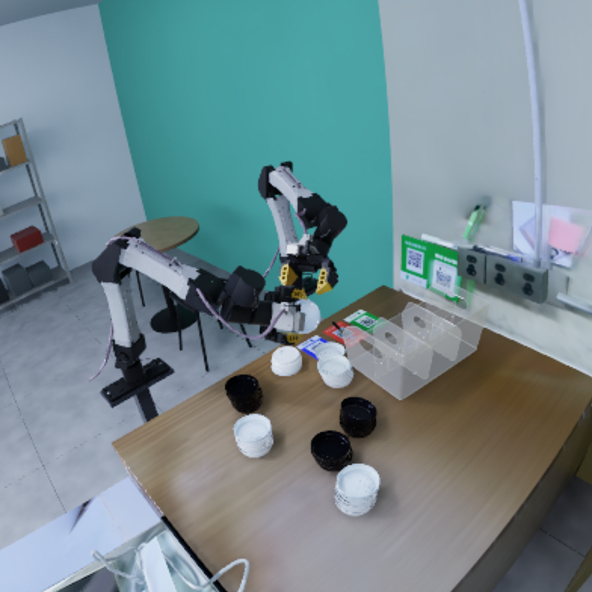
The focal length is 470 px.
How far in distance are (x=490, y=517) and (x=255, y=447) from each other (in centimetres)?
51.3

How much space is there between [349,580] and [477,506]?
0.297 meters

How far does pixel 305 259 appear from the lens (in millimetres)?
1248

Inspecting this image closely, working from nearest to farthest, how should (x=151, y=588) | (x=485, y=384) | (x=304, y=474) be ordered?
(x=151, y=588) < (x=304, y=474) < (x=485, y=384)

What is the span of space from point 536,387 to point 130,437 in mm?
1040

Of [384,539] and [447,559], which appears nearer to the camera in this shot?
[447,559]

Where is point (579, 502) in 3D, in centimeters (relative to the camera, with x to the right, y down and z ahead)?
(139.1, 94.3, 182.1)

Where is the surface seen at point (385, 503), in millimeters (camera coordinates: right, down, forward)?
(184, 404, 849)

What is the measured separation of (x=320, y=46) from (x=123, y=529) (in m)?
2.467

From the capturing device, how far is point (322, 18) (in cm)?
226.2

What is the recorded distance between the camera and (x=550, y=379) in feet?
3.618

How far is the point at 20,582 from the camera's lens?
762 millimetres

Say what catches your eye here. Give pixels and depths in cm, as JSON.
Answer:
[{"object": "grey socket box", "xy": [473, 269], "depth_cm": 124.1}, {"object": "clear divided organizer", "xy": [443, 342], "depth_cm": 109.7}]

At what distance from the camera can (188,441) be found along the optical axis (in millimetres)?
1044

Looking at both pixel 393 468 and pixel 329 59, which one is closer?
pixel 393 468

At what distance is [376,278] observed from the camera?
283.7cm

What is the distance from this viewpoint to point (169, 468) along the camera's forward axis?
97.2 cm

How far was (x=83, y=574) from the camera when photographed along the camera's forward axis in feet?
2.336
